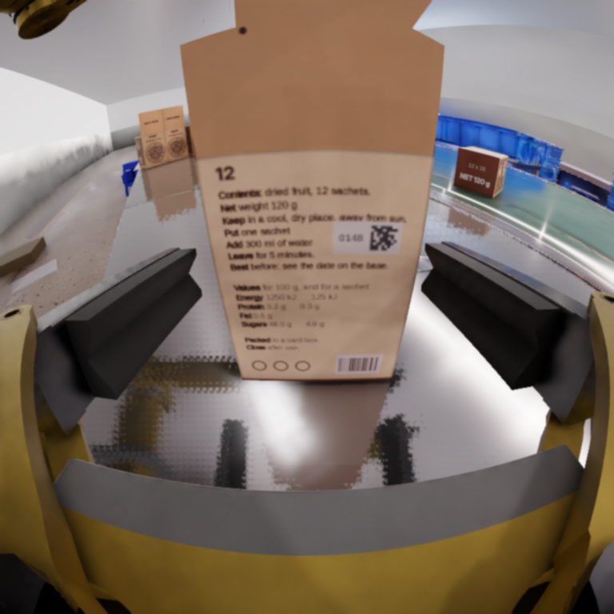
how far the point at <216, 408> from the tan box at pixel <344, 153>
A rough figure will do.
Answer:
12 cm
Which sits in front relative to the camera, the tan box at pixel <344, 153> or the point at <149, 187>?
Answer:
the tan box at pixel <344, 153>
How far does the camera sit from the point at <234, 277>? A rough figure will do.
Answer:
11 cm
